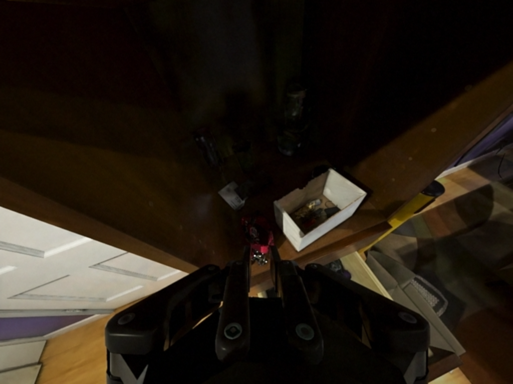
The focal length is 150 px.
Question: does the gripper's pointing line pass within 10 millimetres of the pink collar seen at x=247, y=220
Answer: No.

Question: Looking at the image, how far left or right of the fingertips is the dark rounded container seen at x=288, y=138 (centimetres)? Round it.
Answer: Right: 9 centimetres.

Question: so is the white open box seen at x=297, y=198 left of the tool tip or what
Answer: No.

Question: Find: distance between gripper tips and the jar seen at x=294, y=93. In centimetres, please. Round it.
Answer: 37 centimetres.

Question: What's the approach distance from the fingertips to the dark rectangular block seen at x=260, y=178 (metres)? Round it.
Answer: 0.28 metres.

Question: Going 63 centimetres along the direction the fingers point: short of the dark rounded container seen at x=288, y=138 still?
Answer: No.

